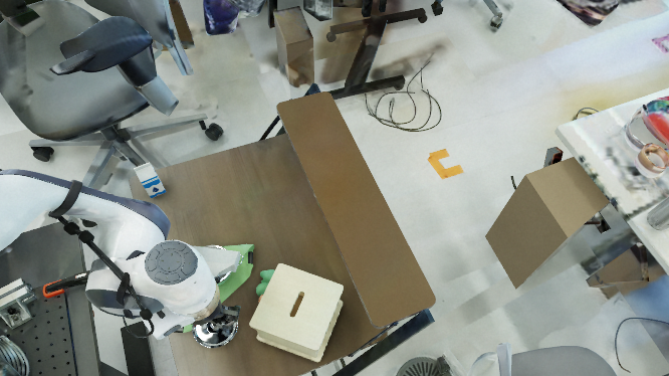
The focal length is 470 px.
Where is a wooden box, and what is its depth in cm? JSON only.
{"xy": [300, 323], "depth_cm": 96.0}
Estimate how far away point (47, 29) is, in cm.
163.6
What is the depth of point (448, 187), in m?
2.128
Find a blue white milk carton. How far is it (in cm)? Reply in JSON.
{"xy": [153, 190], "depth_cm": 116.0}
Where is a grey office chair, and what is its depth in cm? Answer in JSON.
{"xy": [71, 91], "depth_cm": 153.6}
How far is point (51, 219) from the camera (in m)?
1.892
